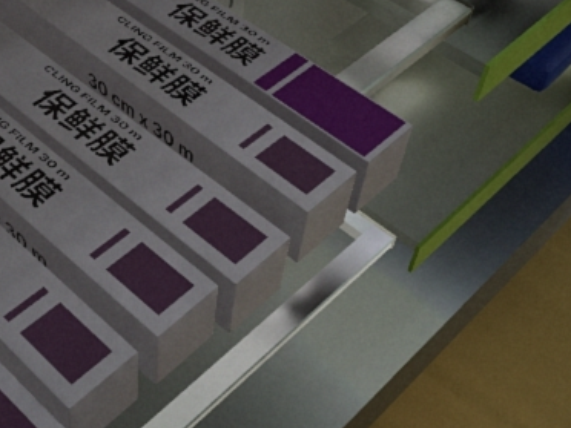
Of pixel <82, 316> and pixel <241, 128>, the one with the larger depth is pixel <241, 128>.
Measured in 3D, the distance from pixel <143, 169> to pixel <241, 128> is 2.5 in.
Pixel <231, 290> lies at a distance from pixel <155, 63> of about 6.2 in.
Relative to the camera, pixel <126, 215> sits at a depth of 18.4 in.
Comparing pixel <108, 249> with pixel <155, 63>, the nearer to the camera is pixel <108, 249>.
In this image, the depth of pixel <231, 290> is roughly 18.0 in.
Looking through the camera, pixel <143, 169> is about 19.3 in away.
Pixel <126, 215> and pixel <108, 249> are 0.9 in apart.
